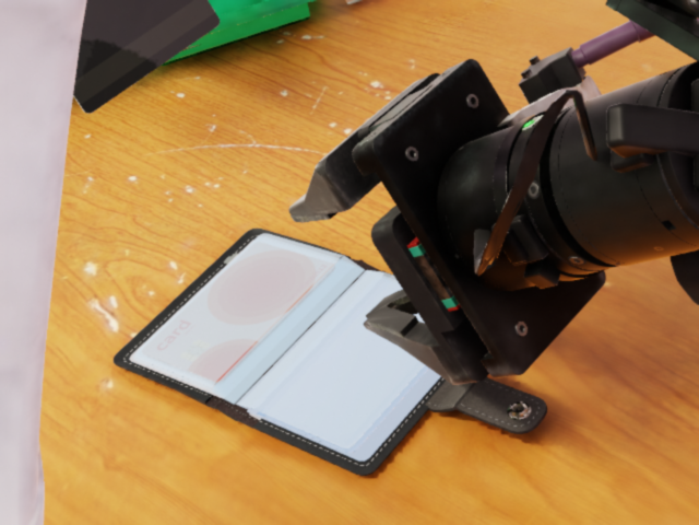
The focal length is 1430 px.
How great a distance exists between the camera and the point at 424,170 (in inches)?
19.92

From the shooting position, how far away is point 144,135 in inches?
32.65

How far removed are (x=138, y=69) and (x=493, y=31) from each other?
0.223m

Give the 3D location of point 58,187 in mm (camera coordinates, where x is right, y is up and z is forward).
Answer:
(-69, 18, 342)

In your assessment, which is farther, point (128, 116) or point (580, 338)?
point (128, 116)

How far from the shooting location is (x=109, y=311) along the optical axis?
710mm

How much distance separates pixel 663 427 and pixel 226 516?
0.590 feet

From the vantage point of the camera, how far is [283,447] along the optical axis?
609mm

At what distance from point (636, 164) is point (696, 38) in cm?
4.3

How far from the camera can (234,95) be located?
83.9 cm

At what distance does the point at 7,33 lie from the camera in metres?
0.312

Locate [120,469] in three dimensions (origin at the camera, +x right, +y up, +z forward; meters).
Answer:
(-0.099, -0.090, 0.623)

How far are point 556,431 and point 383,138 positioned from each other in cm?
15.5

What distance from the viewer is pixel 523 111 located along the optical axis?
0.531 m

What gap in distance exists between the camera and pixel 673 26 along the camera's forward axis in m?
0.441

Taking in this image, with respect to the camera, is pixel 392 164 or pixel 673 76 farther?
pixel 392 164

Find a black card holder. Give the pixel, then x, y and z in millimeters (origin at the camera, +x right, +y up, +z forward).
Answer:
(359, 409), at (4, -62, 602)

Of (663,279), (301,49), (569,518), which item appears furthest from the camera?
(301,49)
